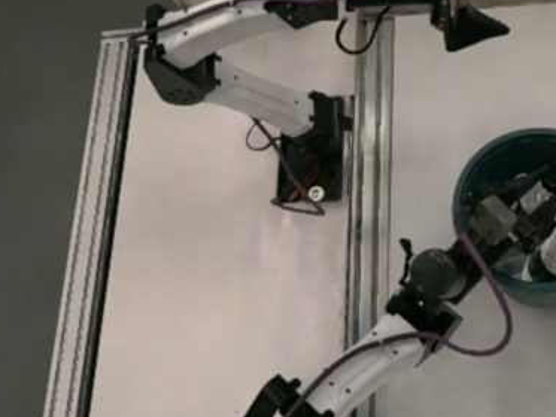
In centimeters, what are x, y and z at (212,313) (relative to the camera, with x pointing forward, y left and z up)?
(143.1, 10.8, -17.6)

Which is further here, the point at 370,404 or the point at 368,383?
the point at 370,404

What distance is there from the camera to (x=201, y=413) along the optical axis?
1.38 metres

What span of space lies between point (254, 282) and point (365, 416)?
29.3cm

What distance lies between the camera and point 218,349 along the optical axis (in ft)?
4.61

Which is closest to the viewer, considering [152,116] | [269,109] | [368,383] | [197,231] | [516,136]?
[368,383]

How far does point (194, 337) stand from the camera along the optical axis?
1.43 meters

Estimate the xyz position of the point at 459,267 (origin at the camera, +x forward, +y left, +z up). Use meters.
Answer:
(0.960, -0.213, -0.070)

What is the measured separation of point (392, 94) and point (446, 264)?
0.60 meters

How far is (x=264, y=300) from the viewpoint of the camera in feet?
4.63

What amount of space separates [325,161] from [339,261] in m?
0.18

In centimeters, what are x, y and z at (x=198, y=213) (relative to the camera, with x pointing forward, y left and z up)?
(150.4, 13.8, -0.8)

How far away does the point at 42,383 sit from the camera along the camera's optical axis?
2.35 meters

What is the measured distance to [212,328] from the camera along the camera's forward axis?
1.42m

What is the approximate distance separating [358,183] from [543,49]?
0.41m

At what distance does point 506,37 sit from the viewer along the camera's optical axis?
1438 millimetres

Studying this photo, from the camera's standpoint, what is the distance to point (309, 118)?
4.275 feet

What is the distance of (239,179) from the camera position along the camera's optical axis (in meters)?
1.50

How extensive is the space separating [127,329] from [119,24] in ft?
4.86

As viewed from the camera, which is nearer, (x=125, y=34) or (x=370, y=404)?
(x=370, y=404)

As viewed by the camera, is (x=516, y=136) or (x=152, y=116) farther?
(x=152, y=116)

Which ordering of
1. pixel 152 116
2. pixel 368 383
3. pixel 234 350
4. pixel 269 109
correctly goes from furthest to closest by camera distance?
pixel 152 116
pixel 234 350
pixel 269 109
pixel 368 383

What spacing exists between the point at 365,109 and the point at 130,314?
54.5 cm
